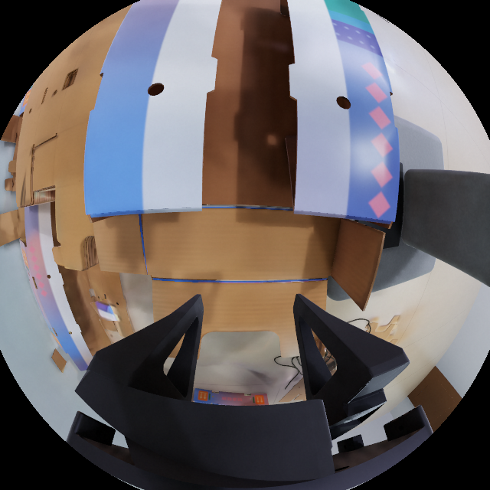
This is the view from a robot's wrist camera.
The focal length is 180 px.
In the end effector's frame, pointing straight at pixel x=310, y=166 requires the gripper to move up.
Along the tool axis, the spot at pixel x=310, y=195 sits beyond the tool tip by 0.035 m.
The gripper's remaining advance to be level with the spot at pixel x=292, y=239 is 0.103 m.
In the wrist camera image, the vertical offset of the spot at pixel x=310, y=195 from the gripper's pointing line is 0.062 m up.
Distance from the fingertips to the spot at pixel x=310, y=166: 0.100 m.
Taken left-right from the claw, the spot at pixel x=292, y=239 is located 0.052 m right.
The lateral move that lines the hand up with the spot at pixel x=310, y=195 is 0.043 m right.
